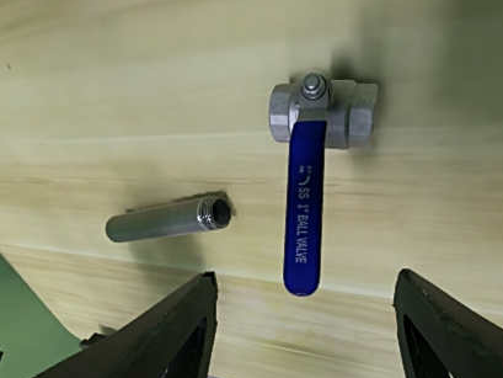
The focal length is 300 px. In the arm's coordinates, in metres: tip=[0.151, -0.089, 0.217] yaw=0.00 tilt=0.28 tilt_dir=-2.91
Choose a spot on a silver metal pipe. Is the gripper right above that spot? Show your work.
Silver metal pipe: pixel (160, 218)
Spot straight below the gripper: (353, 146)
Offset right in the image ≈ -0.179 m
Offset up in the image ≈ -0.091 m
Image right, in the arm's axes = (cos(yaw), sin(yaw)) = (cos(0.00), sin(0.00)) = (1.000, 0.000)
Image up, in the arm's axes = (-sin(yaw), cos(yaw)) = (0.000, 1.000)
Move = offset right × image right + offset up × image up = -0.179 × (1.000, 0.000) + (-0.091) × (0.000, 1.000) = (-0.179, -0.091) m
Goal = tip + move = (0.151, -0.089) + (-0.179, -0.091) = (-0.028, -0.180) m
Distance to move = √((-0.179)² + (-0.091)²) = 0.201 m
Lined up (within 0.02 m)? 0.201 ≥ 0.02, so no
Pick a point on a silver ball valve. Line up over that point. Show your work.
Silver ball valve: pixel (333, 123)
Spot straight below the gripper: (353, 146)
Offset right in the image ≈ -0.011 m
Offset up in the image ≈ 0.019 m
Image right, in the arm's axes = (cos(yaw), sin(yaw)) = (cos(0.00), sin(0.00)) = (1.000, 0.000)
Image up, in the arm's axes = (-sin(yaw), cos(yaw)) = (0.000, 1.000)
Move = offset right × image right + offset up × image up = -0.011 × (1.000, 0.000) + 0.019 × (0.000, 1.000) = (-0.011, 0.019) m
Goal = tip + move = (0.151, -0.089) + (-0.011, 0.019) = (0.140, -0.070) m
Distance to move = √((-0.011)² + 0.019²) = 0.022 m
Lined up to begin with (within 0.02 m)? 0.022 ≥ 0.02, so no
